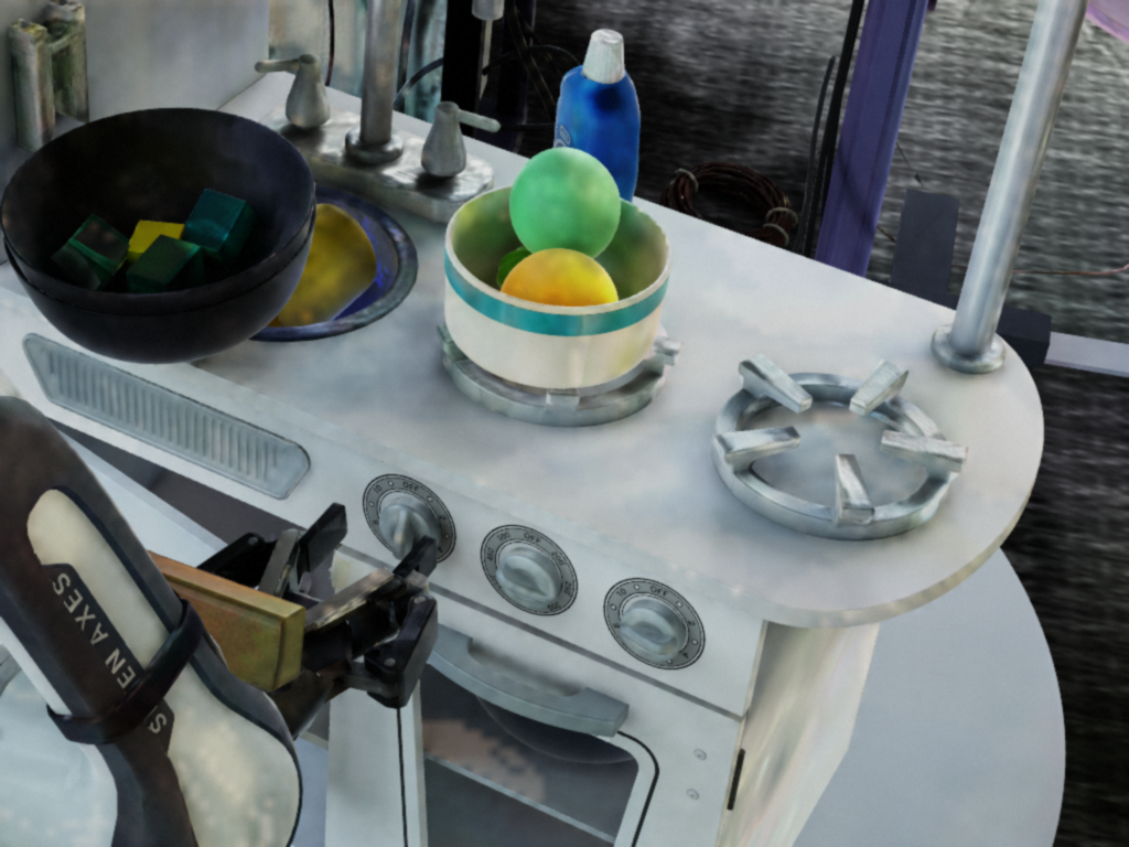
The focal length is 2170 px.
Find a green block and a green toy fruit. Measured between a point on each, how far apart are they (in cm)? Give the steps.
Green block: pixel (213, 216), depth ~ 122.7 cm
Green toy fruit: pixel (556, 182), depth ~ 115.8 cm
Offset in the image plane ~ 19.5 cm
Depth offset = 122.7 - 115.8 = 6.9 cm
Straight-line distance = sqrt(offset in the image plane**2 + depth offset**2) = sqrt(19.5**2 + 6.9**2) = 20.7 cm
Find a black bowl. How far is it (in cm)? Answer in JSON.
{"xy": [164, 343], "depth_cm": 114.7}
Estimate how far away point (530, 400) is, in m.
1.183
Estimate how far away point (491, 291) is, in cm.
113.3
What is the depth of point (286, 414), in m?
1.183
